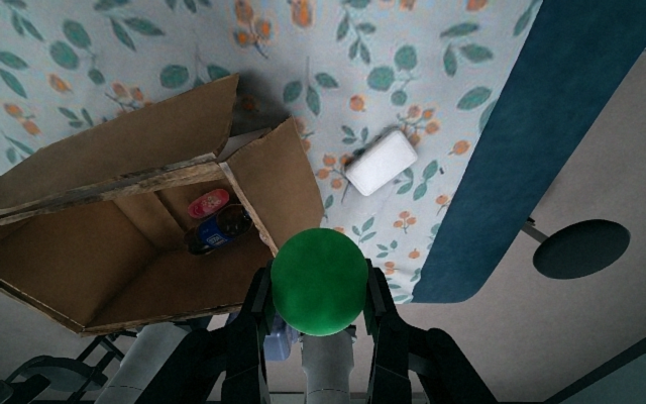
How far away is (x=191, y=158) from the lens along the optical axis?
0.505 feet

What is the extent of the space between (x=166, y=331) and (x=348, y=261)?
28.92 inches

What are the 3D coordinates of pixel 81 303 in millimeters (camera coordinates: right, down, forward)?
(-372, 156, 291)

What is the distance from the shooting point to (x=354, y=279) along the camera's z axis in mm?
99

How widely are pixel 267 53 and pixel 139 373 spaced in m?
0.770

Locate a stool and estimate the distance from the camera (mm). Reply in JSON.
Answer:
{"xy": [565, 258], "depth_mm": 809}

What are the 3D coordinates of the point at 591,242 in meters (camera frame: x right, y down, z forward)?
(1.092, 0.166, 0.767)

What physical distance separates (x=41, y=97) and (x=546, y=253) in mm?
1527

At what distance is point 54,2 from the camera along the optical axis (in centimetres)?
23.0

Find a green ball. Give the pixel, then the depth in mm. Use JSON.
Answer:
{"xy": [307, 275], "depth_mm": 94}

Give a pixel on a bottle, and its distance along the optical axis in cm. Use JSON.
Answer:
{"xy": [203, 236], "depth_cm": 32.8}

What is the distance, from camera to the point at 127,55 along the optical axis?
0.835 feet

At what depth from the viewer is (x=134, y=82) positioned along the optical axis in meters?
0.269

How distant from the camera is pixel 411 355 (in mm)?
81

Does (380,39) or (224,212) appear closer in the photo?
(380,39)

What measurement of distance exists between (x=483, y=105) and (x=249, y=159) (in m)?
0.342

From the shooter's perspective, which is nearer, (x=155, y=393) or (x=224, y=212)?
(x=155, y=393)

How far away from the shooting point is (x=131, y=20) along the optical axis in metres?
0.237

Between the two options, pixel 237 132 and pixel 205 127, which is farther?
pixel 237 132

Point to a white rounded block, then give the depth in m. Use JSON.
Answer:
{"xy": [387, 157], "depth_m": 0.300}

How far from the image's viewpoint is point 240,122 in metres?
0.295

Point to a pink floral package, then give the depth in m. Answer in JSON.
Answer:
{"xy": [199, 210], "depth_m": 0.327}
